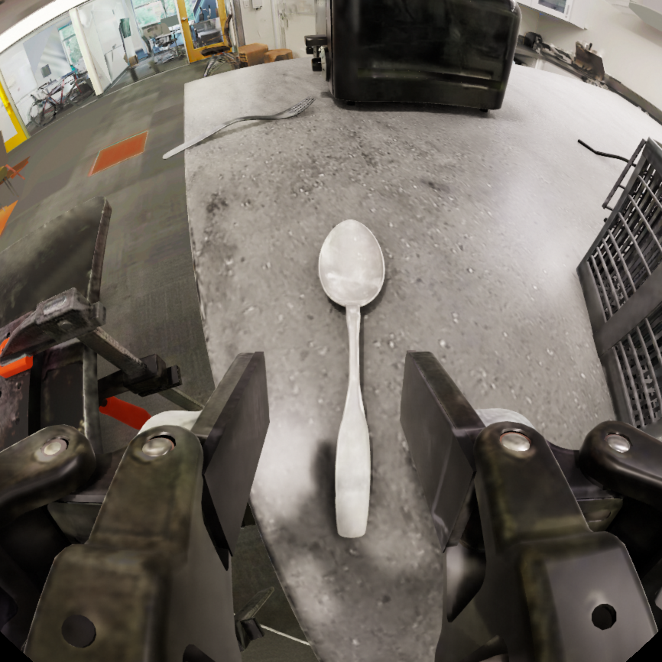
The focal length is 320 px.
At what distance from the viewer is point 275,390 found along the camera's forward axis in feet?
0.511

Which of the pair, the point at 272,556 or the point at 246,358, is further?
the point at 272,556

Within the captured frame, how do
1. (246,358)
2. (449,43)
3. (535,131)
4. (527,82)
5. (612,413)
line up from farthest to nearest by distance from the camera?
(527,82) > (535,131) > (449,43) > (612,413) > (246,358)

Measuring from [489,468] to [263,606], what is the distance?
1.184 meters

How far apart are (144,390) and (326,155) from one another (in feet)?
0.858

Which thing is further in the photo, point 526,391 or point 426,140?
point 426,140

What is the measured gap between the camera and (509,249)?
0.200 meters

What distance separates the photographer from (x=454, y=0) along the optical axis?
0.609ft

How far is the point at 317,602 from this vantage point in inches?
4.11

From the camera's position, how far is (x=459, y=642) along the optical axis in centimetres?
2.3

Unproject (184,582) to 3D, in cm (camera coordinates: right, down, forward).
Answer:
(-1.3, 2.4, 2.1)

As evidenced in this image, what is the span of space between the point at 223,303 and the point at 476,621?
0.609 feet

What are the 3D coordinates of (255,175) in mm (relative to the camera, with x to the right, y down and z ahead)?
(-66, -135, 249)

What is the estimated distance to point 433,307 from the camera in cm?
17.7

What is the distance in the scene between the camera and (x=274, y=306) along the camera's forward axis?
180 mm

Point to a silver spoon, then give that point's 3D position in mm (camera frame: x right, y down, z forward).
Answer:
(349, 278), at (11, -31, 186)

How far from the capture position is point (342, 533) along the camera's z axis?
11.9 centimetres

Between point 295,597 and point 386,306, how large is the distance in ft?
0.519
